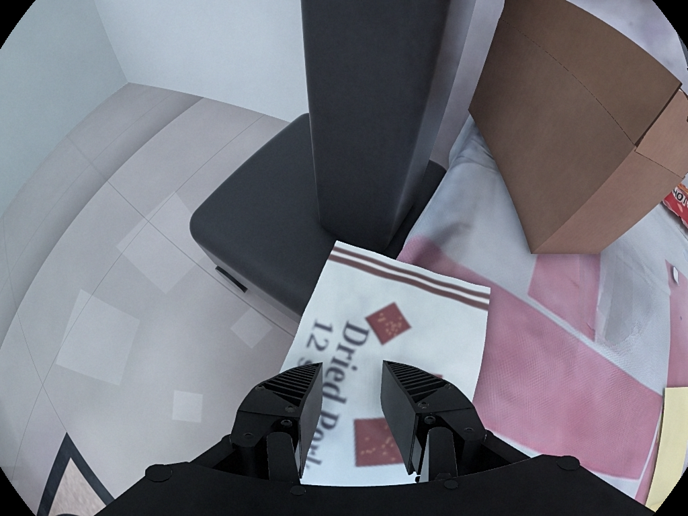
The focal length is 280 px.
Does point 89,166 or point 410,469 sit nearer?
point 410,469

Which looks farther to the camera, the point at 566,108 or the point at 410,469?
the point at 566,108

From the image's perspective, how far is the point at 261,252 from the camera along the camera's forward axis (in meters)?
0.485

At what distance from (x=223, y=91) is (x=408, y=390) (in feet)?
4.640

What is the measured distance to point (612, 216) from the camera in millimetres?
147

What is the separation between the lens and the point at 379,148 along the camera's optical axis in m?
0.278

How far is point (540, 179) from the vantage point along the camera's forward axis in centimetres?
18.5

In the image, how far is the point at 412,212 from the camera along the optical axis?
20.86 inches

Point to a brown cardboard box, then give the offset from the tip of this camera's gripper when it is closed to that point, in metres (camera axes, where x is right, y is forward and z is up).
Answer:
(622, 127), offset (0.162, -0.049, 0.146)

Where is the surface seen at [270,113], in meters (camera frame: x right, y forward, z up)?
(-0.315, 1.047, 0.619)

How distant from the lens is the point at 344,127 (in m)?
0.280

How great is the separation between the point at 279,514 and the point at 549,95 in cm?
27.2

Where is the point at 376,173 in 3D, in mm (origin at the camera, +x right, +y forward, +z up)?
(38, 312, 99)

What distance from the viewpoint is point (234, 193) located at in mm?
547

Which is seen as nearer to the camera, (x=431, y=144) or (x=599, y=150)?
(x=599, y=150)

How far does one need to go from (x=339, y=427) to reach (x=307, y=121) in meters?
0.695

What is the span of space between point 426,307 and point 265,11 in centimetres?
99.0

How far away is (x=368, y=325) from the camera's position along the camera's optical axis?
0.562 feet
